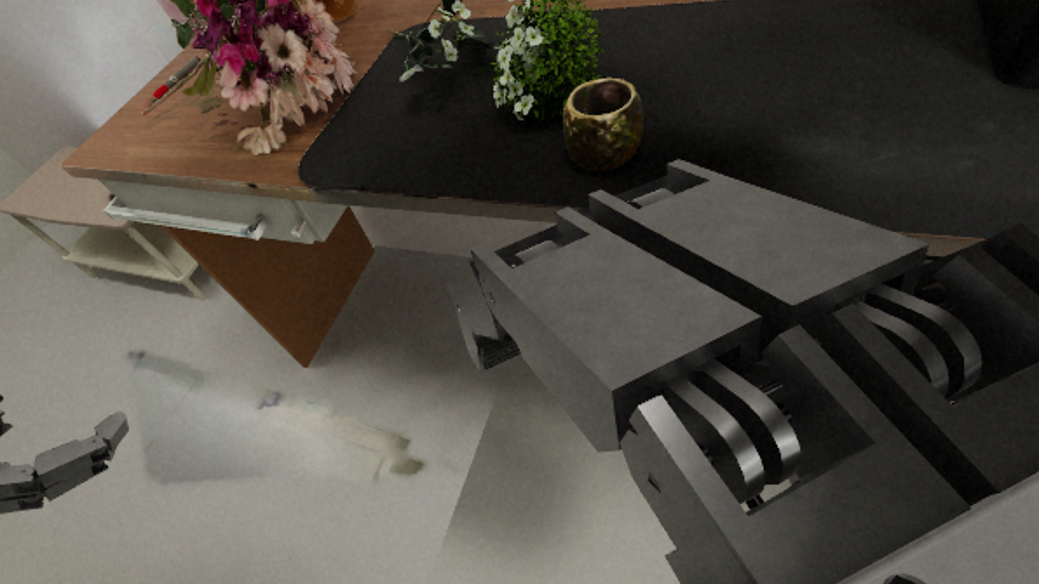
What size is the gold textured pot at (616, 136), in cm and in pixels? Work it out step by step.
Actual span ~ 8.8 cm
Edges: (603, 78), (603, 170)
Span in the image = 170 - 78 = 92 px
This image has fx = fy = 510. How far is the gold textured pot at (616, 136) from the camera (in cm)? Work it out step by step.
Distance = focal length * actual span / span in the image = 510 * 8.8 / 92 = 48.8 cm
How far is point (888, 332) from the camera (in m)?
0.069
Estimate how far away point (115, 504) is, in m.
1.323
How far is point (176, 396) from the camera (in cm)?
148.5
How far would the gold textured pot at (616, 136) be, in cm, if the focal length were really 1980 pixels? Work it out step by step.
Distance = focal length * actual span / span in the image = 1980 * 8.8 / 92 = 189.4 cm
